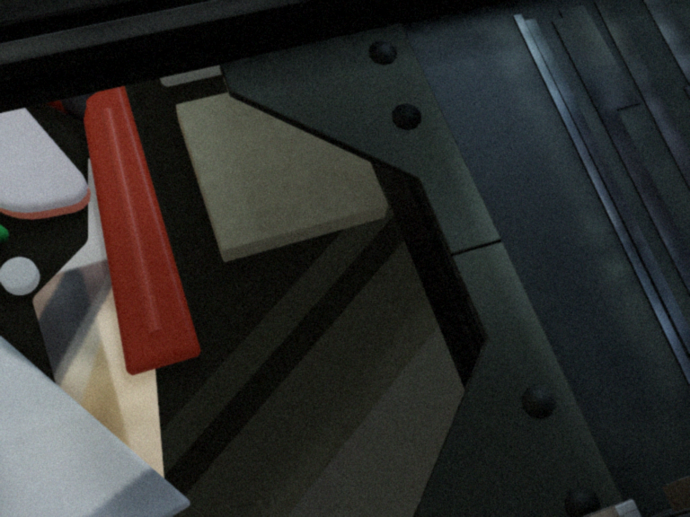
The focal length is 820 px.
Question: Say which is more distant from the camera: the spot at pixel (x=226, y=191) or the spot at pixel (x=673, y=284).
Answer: When the spot at pixel (x=226, y=191) and the spot at pixel (x=673, y=284) are compared by camera distance, the farther is the spot at pixel (x=226, y=191).

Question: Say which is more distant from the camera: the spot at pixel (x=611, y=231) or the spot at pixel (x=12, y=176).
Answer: When the spot at pixel (x=611, y=231) and the spot at pixel (x=12, y=176) are compared by camera distance, the farther is the spot at pixel (x=12, y=176).

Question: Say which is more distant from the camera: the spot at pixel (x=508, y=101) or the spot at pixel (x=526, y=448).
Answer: When the spot at pixel (x=508, y=101) and the spot at pixel (x=526, y=448) are compared by camera distance, the farther is the spot at pixel (x=508, y=101).

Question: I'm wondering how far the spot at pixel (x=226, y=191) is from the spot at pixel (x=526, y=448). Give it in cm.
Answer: The 3D distance between the spot at pixel (x=526, y=448) and the spot at pixel (x=226, y=191) comes to 17.7 centimeters.

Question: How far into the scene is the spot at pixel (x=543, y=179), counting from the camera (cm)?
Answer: The range from the camera to the spot at pixel (x=543, y=179) is 23.1 centimeters.

